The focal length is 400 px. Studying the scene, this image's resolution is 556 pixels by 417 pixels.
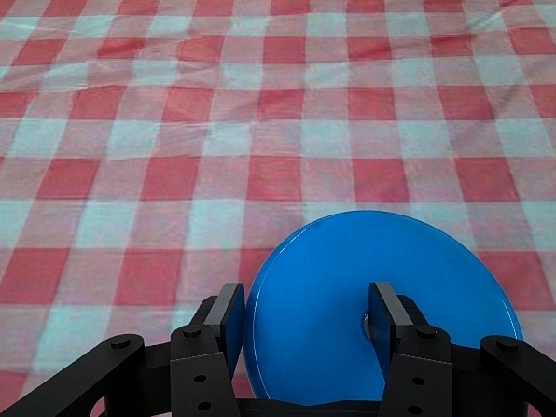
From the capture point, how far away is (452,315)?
0.155 meters

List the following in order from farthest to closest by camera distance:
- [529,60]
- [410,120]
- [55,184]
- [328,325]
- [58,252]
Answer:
[529,60] > [410,120] > [55,184] > [58,252] > [328,325]

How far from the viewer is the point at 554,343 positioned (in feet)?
0.609

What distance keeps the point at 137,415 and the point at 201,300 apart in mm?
93

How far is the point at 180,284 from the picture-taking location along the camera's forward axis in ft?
0.669

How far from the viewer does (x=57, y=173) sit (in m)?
0.242

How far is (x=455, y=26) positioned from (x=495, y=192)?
153 mm

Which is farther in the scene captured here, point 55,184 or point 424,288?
point 55,184

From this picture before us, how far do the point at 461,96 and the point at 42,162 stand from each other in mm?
272

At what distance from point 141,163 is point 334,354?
163 mm

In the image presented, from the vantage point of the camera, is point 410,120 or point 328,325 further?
point 410,120

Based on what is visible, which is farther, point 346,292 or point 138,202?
point 138,202

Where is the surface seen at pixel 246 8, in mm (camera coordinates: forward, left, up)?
(325, 25, 161)

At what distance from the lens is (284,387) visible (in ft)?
0.465

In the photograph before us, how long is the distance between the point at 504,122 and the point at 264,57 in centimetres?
16.7

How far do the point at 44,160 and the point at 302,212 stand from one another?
0.534 ft

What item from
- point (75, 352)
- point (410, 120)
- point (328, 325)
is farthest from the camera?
point (410, 120)

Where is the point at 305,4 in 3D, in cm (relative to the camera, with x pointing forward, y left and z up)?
(32.7, -2.2, 16.6)

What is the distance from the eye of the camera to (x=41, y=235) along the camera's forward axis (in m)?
0.220

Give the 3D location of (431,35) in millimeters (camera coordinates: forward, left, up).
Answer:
(303, -115, 129)

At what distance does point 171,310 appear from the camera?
0.197 m

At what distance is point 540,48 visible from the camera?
29.3 cm

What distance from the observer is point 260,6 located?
32.6 cm
